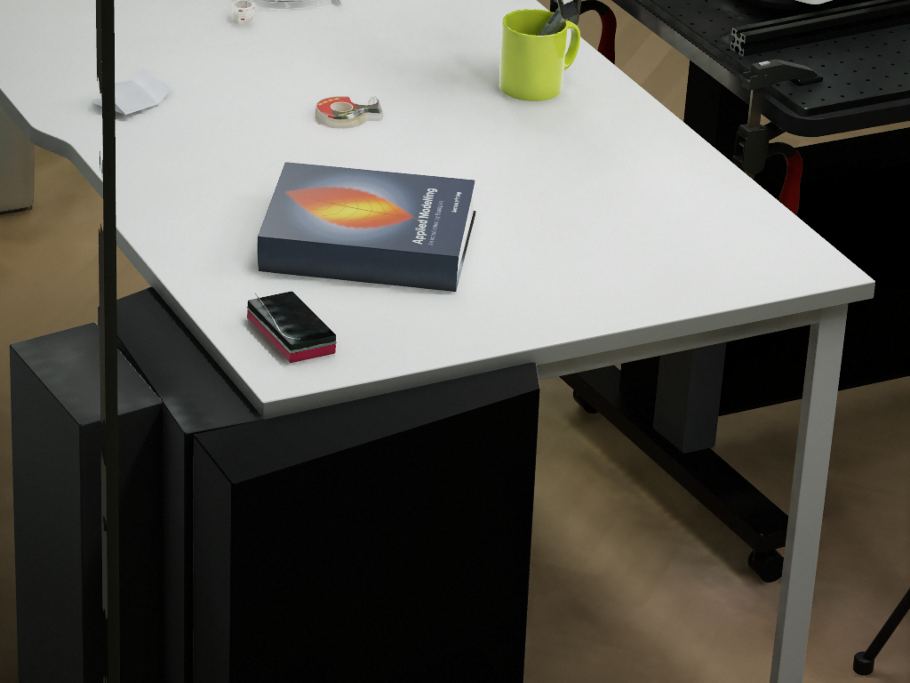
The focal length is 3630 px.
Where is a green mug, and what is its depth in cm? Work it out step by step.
Position in the image: (524, 62)
Opposite edges: (537, 101), (542, 9)
Size in the image = sqrt((542 - 537)^2 + (101 - 9)^2) = 92 px
True size ≈ 12.4 cm
Distance from the camera = focal length * true size / size in the image = 3630 * 12.4 / 92 = 489.3 cm
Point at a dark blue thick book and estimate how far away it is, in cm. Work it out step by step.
Position in the image: (391, 220)
Opposite edges: (265, 215), (469, 236)
Size in the image = sqrt((469 - 265)^2 + (236 - 215)^2) = 205 px
True size ≈ 24.5 cm
Distance from the camera = focal length * true size / size in the image = 3630 * 24.5 / 205 = 433.8 cm
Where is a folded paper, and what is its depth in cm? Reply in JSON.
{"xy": [147, 95], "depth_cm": 464.8}
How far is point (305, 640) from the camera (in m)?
4.049
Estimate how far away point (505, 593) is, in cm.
420.1
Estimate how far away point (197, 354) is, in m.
4.127
